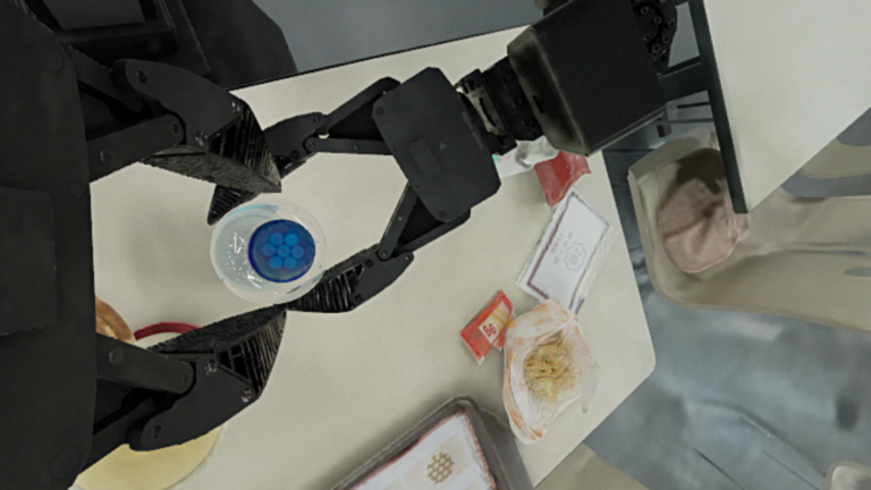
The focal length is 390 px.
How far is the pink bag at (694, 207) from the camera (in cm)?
114.1
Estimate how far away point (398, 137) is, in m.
0.217
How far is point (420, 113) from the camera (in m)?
0.215
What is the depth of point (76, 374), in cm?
6.7
